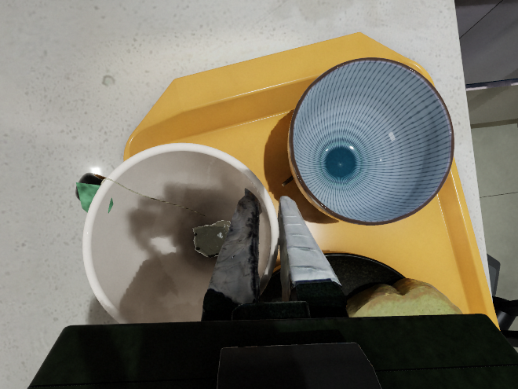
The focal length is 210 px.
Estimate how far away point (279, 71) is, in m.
0.18
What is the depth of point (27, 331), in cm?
20.6
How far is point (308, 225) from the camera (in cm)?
21.1
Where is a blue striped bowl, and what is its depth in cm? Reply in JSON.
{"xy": [387, 159], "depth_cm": 19.2}
